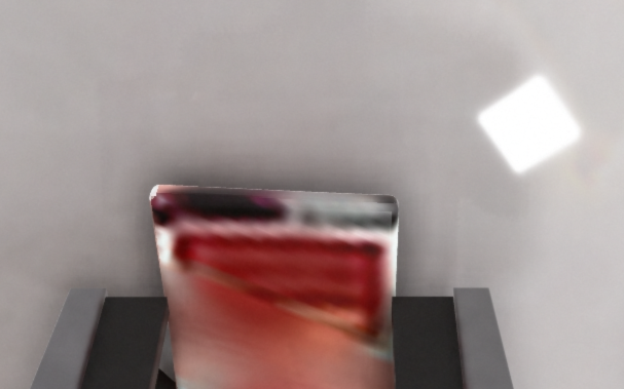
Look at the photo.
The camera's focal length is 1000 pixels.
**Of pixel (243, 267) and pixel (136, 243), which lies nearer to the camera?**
Pixel (243, 267).

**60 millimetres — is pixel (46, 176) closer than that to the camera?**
Nope.

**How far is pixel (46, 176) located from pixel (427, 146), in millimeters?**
52 millimetres.

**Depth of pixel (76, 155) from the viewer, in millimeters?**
138 millimetres.

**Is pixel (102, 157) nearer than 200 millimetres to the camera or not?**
Yep.

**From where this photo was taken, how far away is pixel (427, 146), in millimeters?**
136 millimetres.

